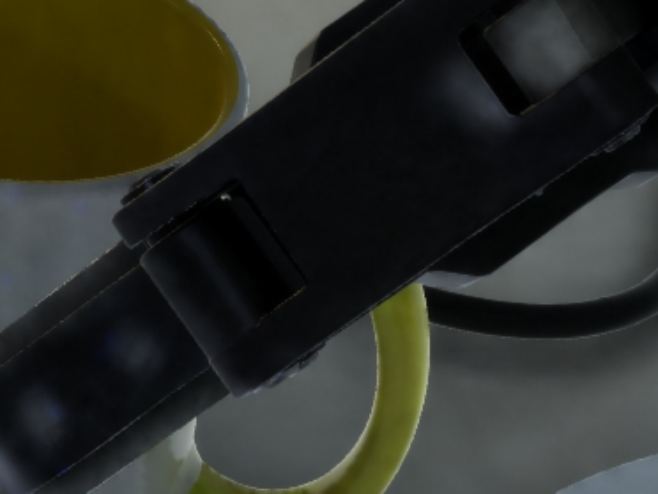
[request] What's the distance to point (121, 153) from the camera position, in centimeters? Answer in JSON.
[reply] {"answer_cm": 78.5}
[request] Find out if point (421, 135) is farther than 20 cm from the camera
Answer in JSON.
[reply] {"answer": true}
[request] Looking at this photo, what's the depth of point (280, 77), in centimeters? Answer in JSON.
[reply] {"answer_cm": 93.4}
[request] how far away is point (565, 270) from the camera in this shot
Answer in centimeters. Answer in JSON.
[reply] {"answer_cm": 88.8}
